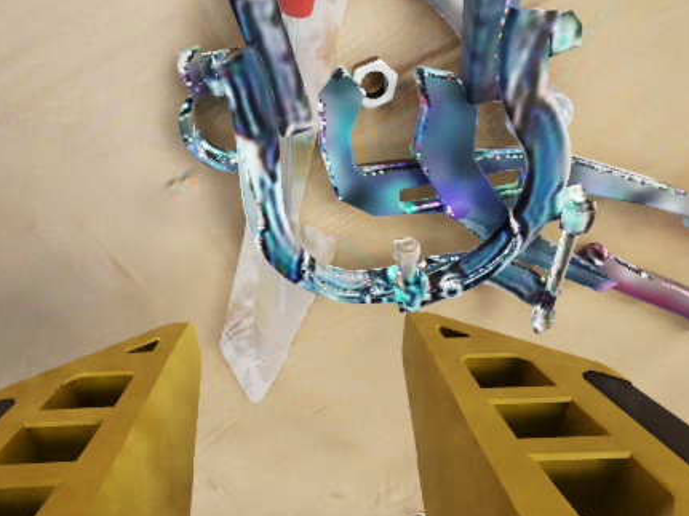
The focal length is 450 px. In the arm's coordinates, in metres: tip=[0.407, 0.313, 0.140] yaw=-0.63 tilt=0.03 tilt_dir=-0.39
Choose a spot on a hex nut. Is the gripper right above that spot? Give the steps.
Hex nut: pixel (384, 91)
Where the gripper would land: (290, 175)
Error right in the picture ≈ 0.032 m
Error up in the picture ≈ 0.027 m
Picture right, in the arm's axes = (cos(yaw), sin(yaw)) = (cos(-0.63), sin(-0.63)) = (0.808, -0.589)
Picture up, in the arm's axes = (-sin(yaw), cos(yaw)) = (0.589, 0.808)
Move = error right · picture right + error up · picture up = 0.032 · (0.808, -0.589) + 0.027 · (0.589, 0.808) = (0.042, 0.003) m
New position = tip + move = (0.407, 0.313) + (0.042, 0.003) = (0.449, 0.316) m
Distance to move = √(0.042² + 0.003²) = 0.042 m
Lined up (within 0.02 m)? 0.042 ≥ 0.02, so no
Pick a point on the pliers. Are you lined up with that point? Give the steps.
Pliers: pixel (465, 202)
Where the gripper would land: (290, 175)
Error right in the picture ≈ 0.060 m
Error up in the picture ≈ -0.008 m
Picture right, in the arm's axes = (cos(yaw), sin(yaw)) = (cos(-0.63), sin(-0.63)) = (0.808, -0.589)
Picture up, in the arm's axes = (-sin(yaw), cos(yaw)) = (0.589, 0.808)
Move = error right · picture right + error up · picture up = 0.060 · (0.808, -0.589) + (-0.008) · (0.589, 0.808) = (0.044, -0.042) m
New position = tip + move = (0.407, 0.313) + (0.044, -0.042) = (0.451, 0.271) m
Distance to move = √(0.044² + (-0.042)²) = 0.061 m
Lined up (within 0.02 m)? 0.061 ≥ 0.02, so no
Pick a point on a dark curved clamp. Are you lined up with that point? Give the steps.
Dark curved clamp: pixel (507, 67)
Where the gripper would land: (290, 175)
Error right in the picture ≈ 0.061 m
Error up in the picture ≈ 0.039 m
Picture right, in the arm's axes = (cos(yaw), sin(yaw)) = (cos(-0.63), sin(-0.63)) = (0.808, -0.589)
Picture up, in the arm's axes = (-sin(yaw), cos(yaw)) = (0.589, 0.808)
Move = error right · picture right + error up · picture up = 0.061 · (0.808, -0.589) + 0.039 · (0.589, 0.808) = (0.072, -0.004) m
New position = tip + move = (0.407, 0.313) + (0.072, -0.004) = (0.479, 0.309) m
Distance to move = √(0.072² + (-0.004)²) = 0.072 m
Lined up (within 0.02 m)? 0.072 ≥ 0.02, so no
